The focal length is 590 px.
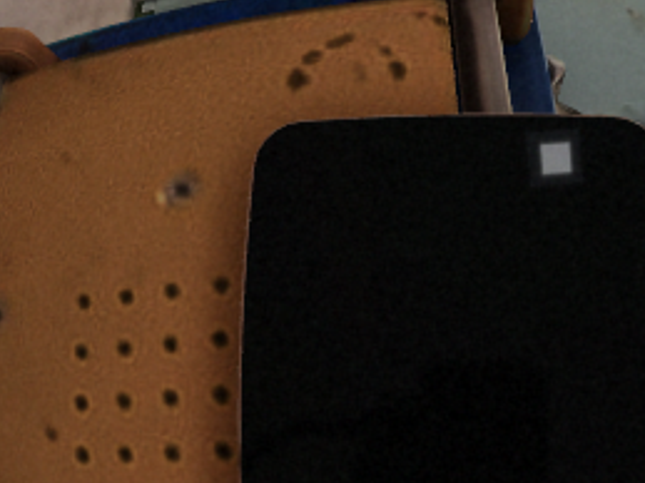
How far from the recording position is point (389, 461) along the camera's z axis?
85mm

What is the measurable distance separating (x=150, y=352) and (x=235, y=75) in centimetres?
5.8

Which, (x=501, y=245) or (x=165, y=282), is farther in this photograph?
(x=165, y=282)

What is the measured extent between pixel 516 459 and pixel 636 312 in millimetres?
30

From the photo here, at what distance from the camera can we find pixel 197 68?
4.94 inches

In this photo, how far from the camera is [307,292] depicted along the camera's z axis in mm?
96

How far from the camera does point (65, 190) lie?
4.87 inches

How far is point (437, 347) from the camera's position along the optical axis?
89mm

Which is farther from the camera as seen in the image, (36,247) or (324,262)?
(36,247)

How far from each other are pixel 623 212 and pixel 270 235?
0.194 ft

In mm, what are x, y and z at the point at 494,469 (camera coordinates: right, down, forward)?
(25, 34, 81)

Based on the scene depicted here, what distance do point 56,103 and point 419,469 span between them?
0.377ft

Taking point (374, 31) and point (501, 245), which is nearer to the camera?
point (501, 245)

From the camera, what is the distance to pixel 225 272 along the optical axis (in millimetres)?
109

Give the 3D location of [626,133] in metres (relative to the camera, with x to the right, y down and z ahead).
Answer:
(0.052, -0.020, 0.093)

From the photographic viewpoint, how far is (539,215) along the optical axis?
91 millimetres

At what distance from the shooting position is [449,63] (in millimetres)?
113

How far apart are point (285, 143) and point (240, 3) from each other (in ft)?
0.27

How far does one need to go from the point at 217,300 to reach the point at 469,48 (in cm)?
6.9

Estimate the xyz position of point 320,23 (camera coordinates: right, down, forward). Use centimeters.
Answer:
(-0.2, -4.7, 12.3)

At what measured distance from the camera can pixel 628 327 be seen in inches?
3.27
